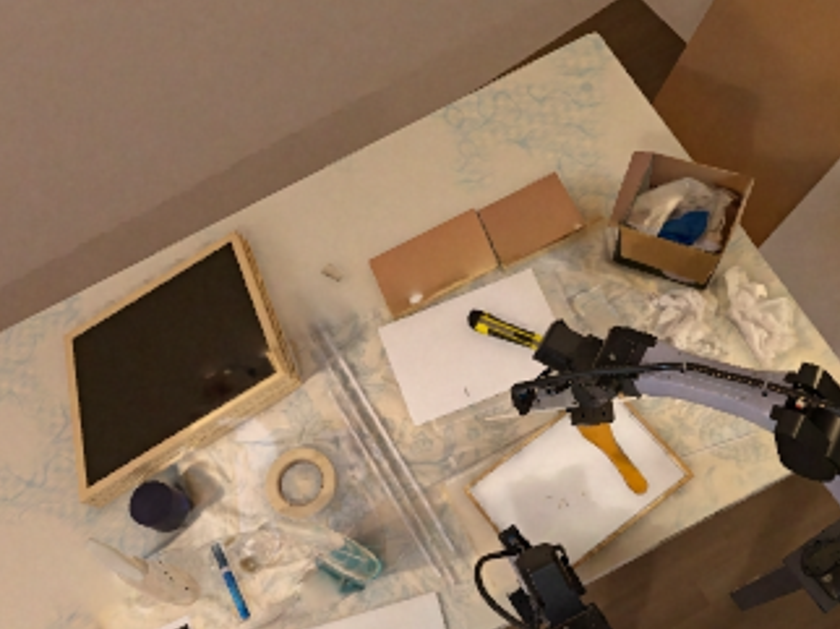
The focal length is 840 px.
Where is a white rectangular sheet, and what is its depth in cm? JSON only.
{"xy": [439, 371], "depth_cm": 144.9}
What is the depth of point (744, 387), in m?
0.966
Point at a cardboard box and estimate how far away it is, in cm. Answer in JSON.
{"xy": [697, 270], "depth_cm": 136.1}
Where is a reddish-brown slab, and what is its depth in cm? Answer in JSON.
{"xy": [408, 291], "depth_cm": 149.4}
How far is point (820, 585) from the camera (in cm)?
124.9
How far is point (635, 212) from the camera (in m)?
1.417
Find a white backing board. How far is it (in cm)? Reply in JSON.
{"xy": [564, 460], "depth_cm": 136.4}
